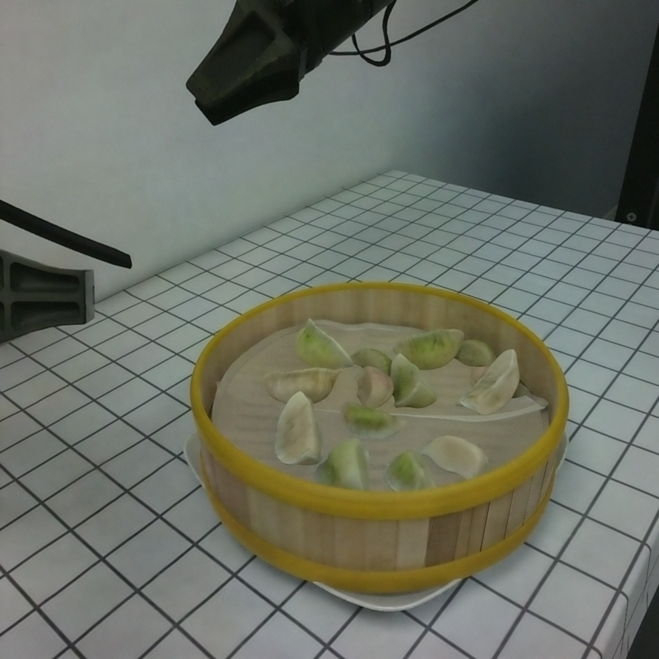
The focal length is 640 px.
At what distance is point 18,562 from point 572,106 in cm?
173.9

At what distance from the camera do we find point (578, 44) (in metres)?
1.622

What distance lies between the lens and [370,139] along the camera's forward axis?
105.1 centimetres

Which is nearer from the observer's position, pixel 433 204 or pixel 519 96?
pixel 433 204

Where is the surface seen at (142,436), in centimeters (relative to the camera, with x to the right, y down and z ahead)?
(-15.7, 9.0, 53.5)

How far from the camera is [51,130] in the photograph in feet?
2.062

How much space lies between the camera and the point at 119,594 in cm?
40.6

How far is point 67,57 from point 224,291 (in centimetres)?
28.6

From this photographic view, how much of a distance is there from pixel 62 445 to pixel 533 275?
0.546m

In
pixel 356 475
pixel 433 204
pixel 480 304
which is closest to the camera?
pixel 356 475

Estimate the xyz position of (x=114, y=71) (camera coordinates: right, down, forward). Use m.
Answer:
(-0.223, -0.267, 0.661)

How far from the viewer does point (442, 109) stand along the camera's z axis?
1200 millimetres

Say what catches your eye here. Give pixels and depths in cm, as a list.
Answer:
- beige dumpling [302, 431]: 42.3 cm
- green dumpling [418, 394]: 45.3 cm
- bamboo steamer basket [506, 504]: 36.8 cm

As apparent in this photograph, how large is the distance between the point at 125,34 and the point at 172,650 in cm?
58.1

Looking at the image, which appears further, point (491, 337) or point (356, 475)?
point (491, 337)

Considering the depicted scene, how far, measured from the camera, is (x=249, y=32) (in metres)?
0.435

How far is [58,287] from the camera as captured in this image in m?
0.231

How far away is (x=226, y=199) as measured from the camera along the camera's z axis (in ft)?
2.761
